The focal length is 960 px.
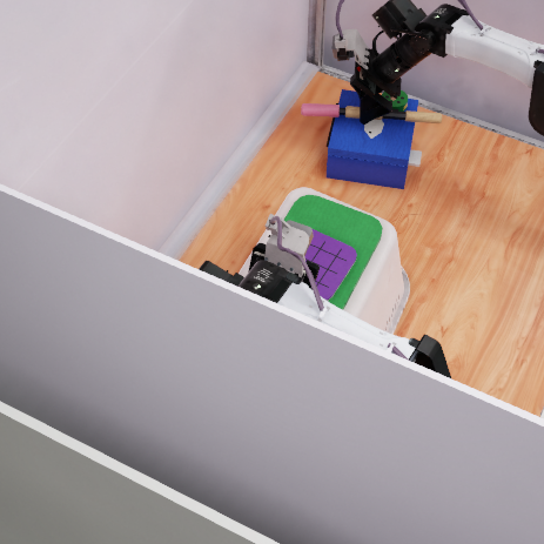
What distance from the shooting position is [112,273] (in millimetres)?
679

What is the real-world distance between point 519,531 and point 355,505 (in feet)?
0.48

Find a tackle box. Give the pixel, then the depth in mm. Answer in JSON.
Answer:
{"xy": [376, 152], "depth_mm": 1851}

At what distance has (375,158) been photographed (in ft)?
6.08

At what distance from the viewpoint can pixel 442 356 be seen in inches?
48.07

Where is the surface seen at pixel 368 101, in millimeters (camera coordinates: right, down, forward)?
(182, -323, 1833)

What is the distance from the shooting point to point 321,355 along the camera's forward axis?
622mm

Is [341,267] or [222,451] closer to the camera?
[222,451]

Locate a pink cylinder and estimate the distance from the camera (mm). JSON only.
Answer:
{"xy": [308, 108], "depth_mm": 1894}

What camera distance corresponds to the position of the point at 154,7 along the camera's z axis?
145.6cm

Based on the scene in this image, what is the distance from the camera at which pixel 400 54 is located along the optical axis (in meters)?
1.75

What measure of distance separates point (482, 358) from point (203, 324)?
3.575 feet

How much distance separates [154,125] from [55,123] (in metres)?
0.29

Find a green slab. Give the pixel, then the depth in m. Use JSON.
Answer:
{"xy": [322, 210], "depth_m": 1.634}

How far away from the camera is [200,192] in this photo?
189.2 cm

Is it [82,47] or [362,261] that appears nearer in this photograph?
[82,47]

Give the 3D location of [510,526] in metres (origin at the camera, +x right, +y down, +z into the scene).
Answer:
(0.165, 0.176, 0.666)

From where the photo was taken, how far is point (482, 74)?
6.537 feet

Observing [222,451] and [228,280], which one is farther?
[228,280]

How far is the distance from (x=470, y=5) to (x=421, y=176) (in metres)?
0.34
